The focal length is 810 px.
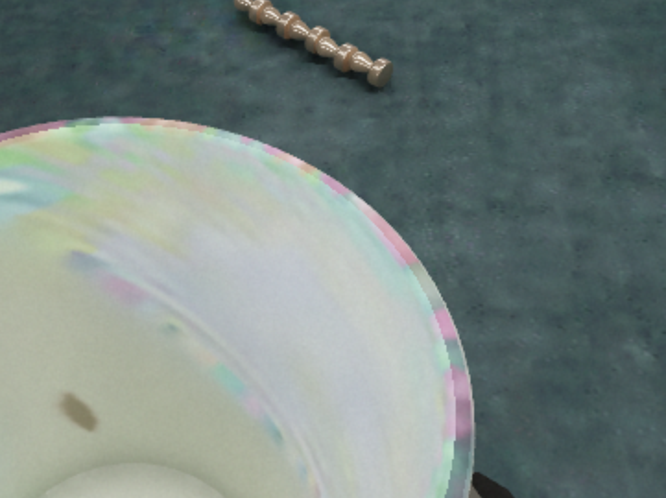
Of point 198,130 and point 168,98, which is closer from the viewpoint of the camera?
point 198,130

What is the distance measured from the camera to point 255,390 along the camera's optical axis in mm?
139

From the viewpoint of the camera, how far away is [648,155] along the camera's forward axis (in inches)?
12.37

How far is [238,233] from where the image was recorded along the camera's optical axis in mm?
120

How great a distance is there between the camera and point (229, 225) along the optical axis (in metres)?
0.12

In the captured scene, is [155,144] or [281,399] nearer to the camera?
[155,144]

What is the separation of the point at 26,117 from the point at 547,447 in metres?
0.22

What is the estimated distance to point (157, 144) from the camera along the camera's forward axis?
4.39 inches

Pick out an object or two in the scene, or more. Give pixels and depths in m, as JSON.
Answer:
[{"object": "beaded rod", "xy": [288, 28], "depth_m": 0.342}]

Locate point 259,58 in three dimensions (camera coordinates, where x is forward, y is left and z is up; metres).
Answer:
(0.339, 0.032, 0.082)

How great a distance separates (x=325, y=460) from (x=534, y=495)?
115 millimetres

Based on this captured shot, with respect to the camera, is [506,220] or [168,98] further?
[168,98]

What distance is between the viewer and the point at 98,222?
0.392 ft

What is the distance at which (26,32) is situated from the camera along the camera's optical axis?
342 mm

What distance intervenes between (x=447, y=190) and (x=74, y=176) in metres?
0.20

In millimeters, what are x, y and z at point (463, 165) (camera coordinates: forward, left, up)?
(304, -47, 31)

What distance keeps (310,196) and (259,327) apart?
30 millimetres

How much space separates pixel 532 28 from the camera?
0.36 metres
